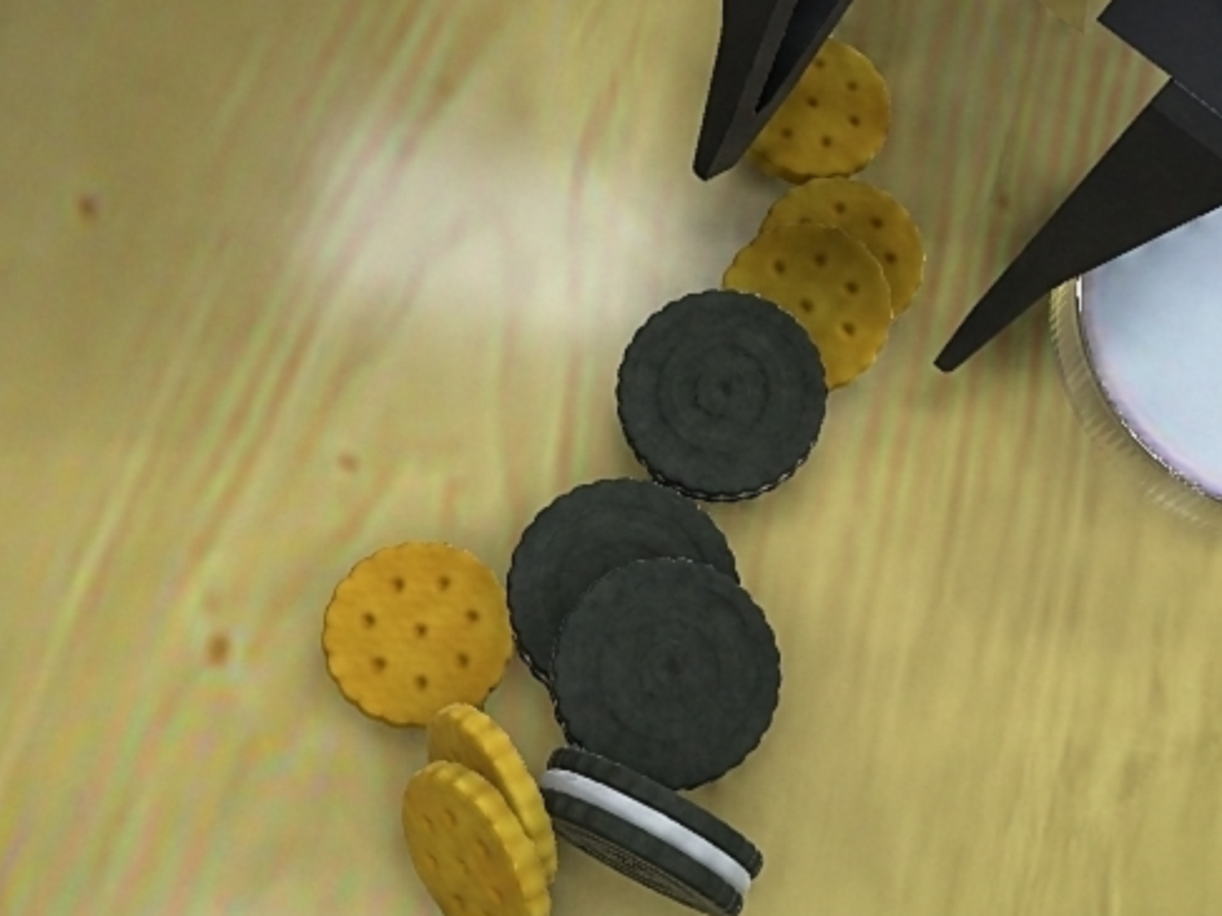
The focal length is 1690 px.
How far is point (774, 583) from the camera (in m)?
0.323
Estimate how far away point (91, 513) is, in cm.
31.1
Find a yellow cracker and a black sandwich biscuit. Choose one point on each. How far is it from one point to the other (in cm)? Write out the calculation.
Yellow cracker: at (437, 628), depth: about 30.6 cm
Black sandwich biscuit: at (728, 385), depth: about 31.9 cm
Gap in the image plane: about 6.9 cm
Depth gap = 31.9 - 30.6 = 1.3 cm
Straight-line distance = sqrt(gap in the image plane^2 + depth gap^2) = sqrt(6.9^2 + 1.3^2) = 7.0 cm
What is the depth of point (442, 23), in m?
0.355
